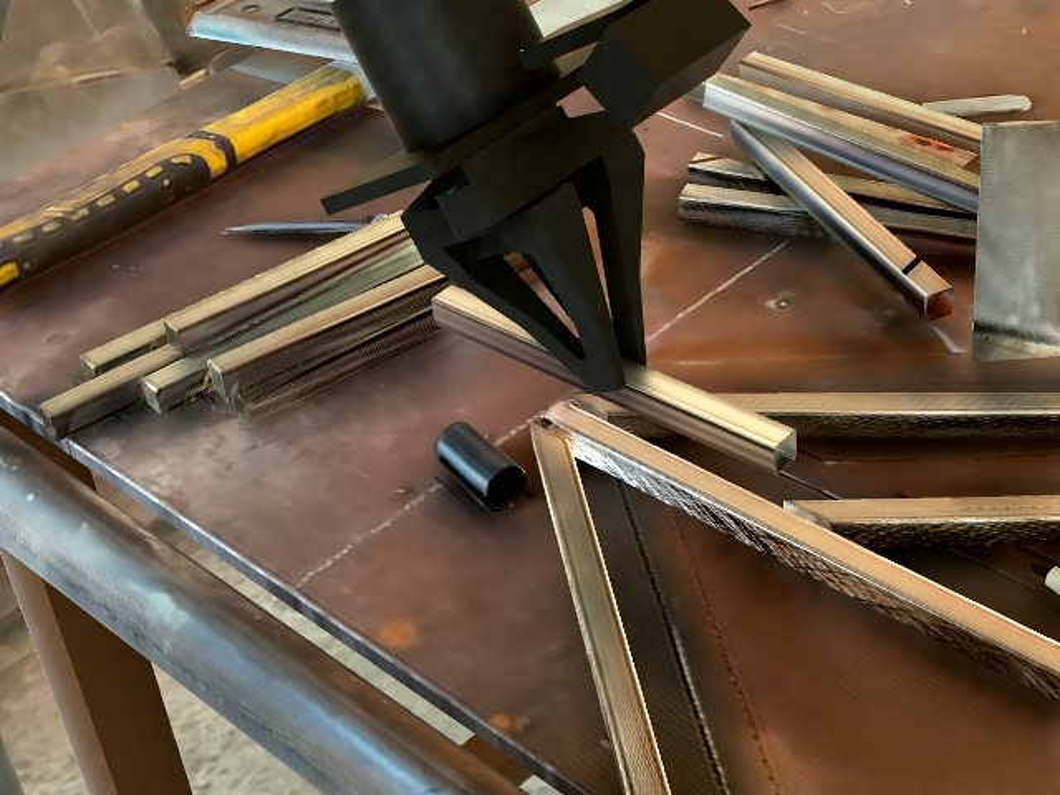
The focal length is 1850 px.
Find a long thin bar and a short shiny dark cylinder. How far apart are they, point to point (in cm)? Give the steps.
Long thin bar: pixel (395, 237), depth ≈ 75.0 cm
Short shiny dark cylinder: pixel (469, 451), depth ≈ 64.3 cm
Gap across the image ≈ 9.0 cm
Depth gap = 75.0 − 64.3 = 10.7 cm
Total distance = √(gap across the image² + depth gap²) = √(9.0² + 10.7²) = 14.0 cm
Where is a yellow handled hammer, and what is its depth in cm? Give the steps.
Location: (101, 196)
Edges: (163, 145), (189, 198)
Span in pixels = √((189 − 163)² + (198 − 145)²) = 59 px
Actual span ≈ 2.7 cm
Distance = focal length × actual span ÷ span in pixels = 1850 × 2.7 ÷ 59 = 84.7 cm
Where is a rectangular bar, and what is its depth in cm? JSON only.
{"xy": [709, 206], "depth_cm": 76.9}
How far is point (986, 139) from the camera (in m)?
0.630
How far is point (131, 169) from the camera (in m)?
0.816
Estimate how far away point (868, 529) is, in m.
0.602
